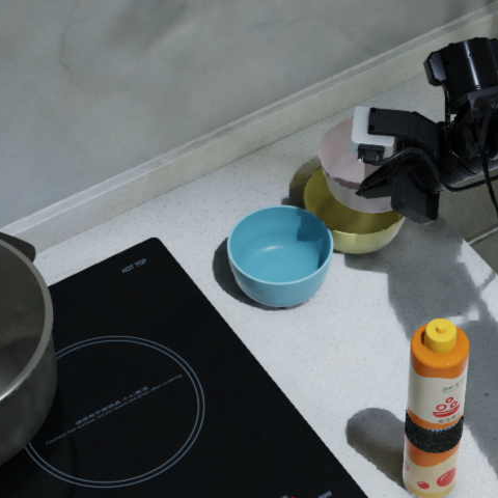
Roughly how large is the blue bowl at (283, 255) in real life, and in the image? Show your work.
True span ≈ 11.2 cm
Opposite edges: (228, 256), (332, 256)
Span in pixels = 332 − 228 = 104 px
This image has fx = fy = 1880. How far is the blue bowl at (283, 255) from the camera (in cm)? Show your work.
Distance = focal length × true span / span in pixels = 1880 × 11.2 / 104 = 202.5 cm
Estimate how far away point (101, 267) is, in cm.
203.7
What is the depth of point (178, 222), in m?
2.084
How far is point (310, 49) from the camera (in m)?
2.113
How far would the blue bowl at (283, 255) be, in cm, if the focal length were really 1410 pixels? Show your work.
Distance = focal length × true span / span in pixels = 1410 × 11.2 / 104 = 151.8 cm
